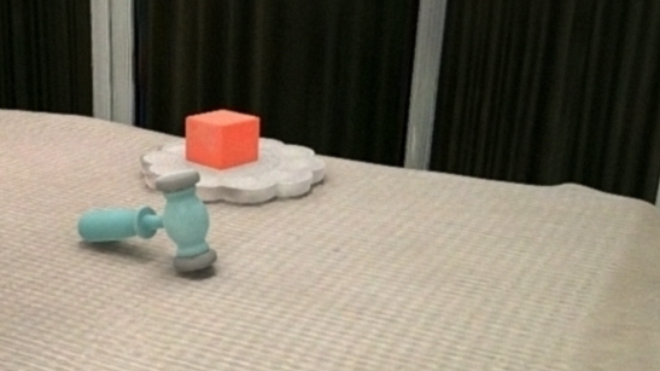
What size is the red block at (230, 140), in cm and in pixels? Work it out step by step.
True size ≈ 7.2 cm
Edges: (186, 140), (259, 140)
Size in pixels = 259 − 186 = 73 px
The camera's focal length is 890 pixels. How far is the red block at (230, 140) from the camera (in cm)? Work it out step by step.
Distance from the camera = focal length × true size ÷ size in pixels = 890 × 7.2 ÷ 73 = 87.8 cm
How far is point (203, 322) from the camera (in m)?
0.590
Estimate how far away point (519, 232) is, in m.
0.751
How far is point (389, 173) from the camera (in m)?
0.906
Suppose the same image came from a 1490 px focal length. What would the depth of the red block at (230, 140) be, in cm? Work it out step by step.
Distance from the camera = focal length × true size ÷ size in pixels = 1490 × 7.2 ÷ 73 = 147.0 cm
